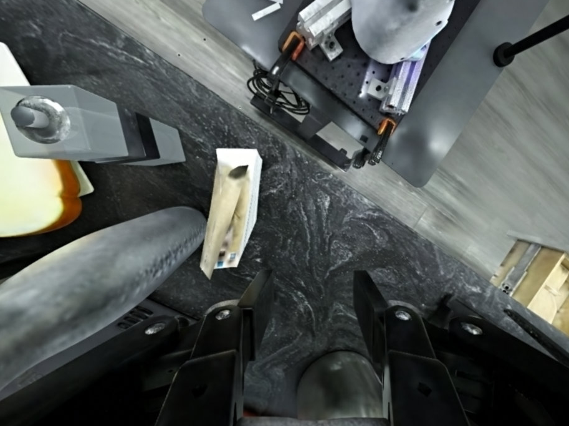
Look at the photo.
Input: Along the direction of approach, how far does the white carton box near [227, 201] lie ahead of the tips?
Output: About 3.8 cm
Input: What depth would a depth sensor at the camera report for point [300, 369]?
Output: About 37.6 cm
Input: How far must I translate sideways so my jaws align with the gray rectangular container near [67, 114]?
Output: Left 17.0 cm
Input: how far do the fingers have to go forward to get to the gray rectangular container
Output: About 3.0 cm
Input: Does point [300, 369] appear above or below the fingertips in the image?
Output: Below
